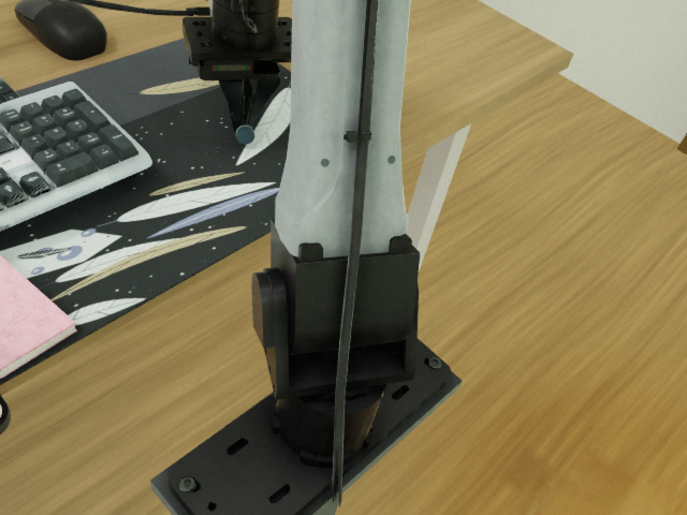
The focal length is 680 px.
How far is the computer mouse @ (71, 28) from me, looking through this camera?
A: 6 inches
B: 28 inches
C: 17 inches
D: 10 inches

B

Roughly how far is the spot at pixel (242, 435) from the computer mouse @ (71, 28) in the actual scene?
A: 101 inches
B: 20 inches
C: 59 inches
D: 34 inches

B

If I'm looking through this camera, how far away is the spot at pixel (1, 236)?
A: 21 inches
B: 45 inches
C: 5 inches
D: 10 inches

A

Depth estimate for the spot at pixel (130, 300), please.
A: 10 inches
B: 20 inches
C: 89 inches
D: 43 inches

B

Estimate depth: the spot at pixel (171, 254).
A: 22 inches
B: 42 inches
C: 83 inches
D: 161 inches

A

